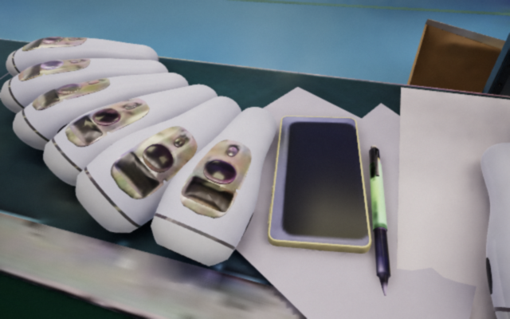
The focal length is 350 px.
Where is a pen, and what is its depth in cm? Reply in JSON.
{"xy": [379, 246], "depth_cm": 27.0}
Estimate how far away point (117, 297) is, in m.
0.262
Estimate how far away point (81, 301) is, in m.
0.267
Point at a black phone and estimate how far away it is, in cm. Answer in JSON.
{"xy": [334, 206], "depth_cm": 29.9}
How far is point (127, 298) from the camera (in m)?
0.261
